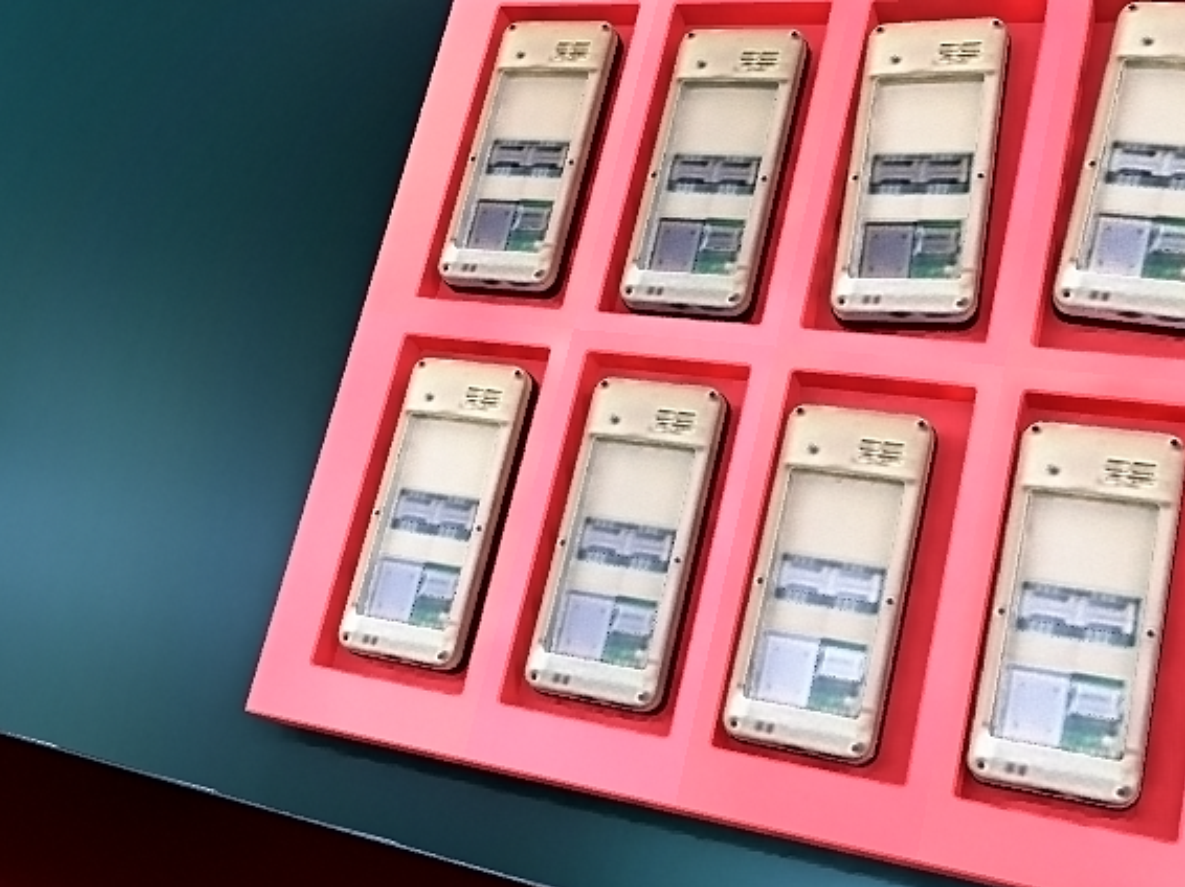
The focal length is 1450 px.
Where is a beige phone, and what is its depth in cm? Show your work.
Location: (909, 107)
Opposite edges: (850, 164), (996, 181)
Size in pixels = √((996 − 850)² + (181 − 164)²) = 147 px
Real size ≈ 4.9 cm
Distance = focal length × real size ÷ size in pixels = 1450 × 4.9 ÷ 147 = 48.3 cm
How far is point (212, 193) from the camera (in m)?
0.644
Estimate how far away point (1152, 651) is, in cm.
41.8
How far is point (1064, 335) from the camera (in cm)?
47.1
